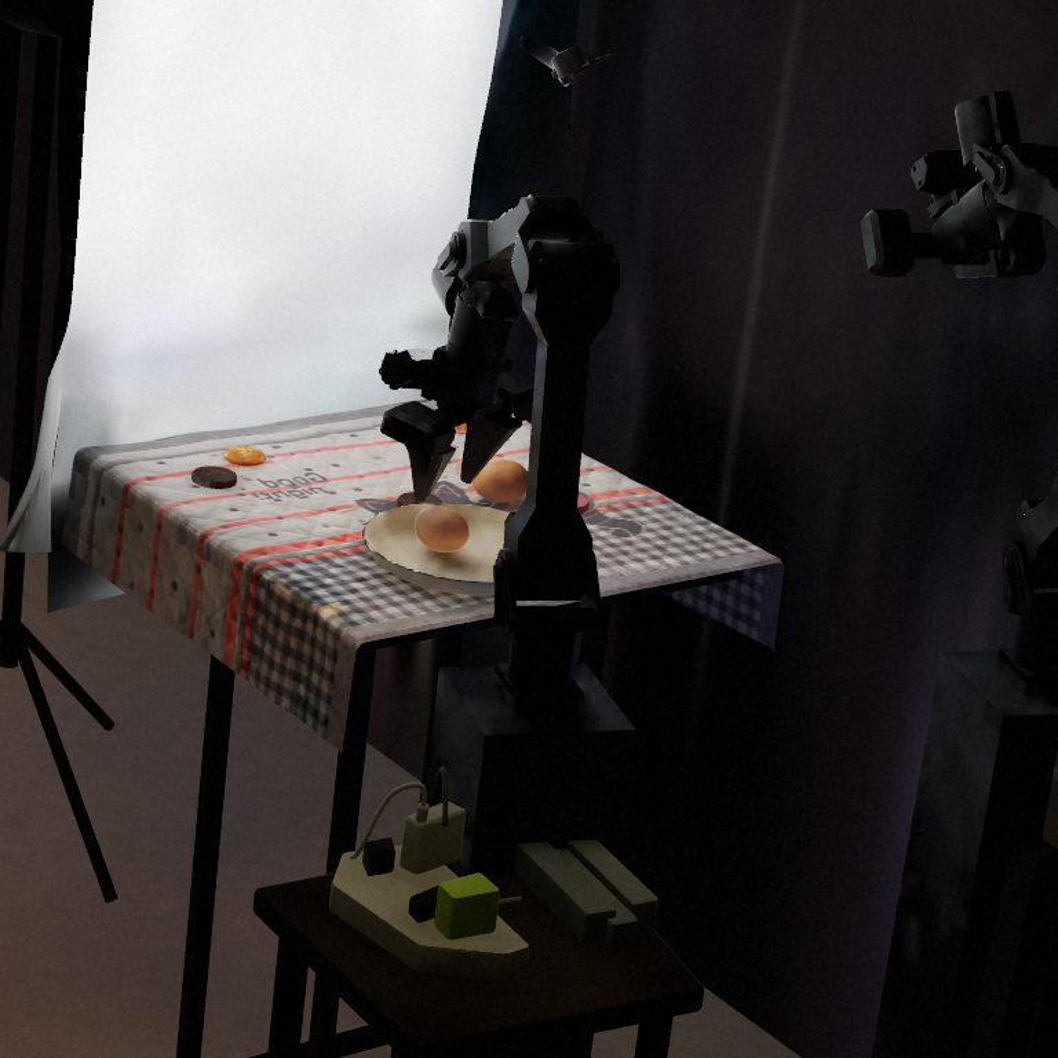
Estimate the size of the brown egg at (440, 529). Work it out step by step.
Actual size ≈ 5.4 cm
Opposite edges: (415, 529), (469, 529)
Size in the image = 469 − 415 = 54 px
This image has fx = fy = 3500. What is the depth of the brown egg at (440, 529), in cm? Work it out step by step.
Depth = focal length × actual size ÷ size in the image = 3500 × 5.4 ÷ 54 = 350.0 cm
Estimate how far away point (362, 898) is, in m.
2.972
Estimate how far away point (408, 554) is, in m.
3.382
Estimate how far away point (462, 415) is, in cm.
331.8
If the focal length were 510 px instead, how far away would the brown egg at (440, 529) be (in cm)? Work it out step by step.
Depth = focal length × actual size ÷ size in the image = 510 × 5.4 ÷ 54 = 51.0 cm
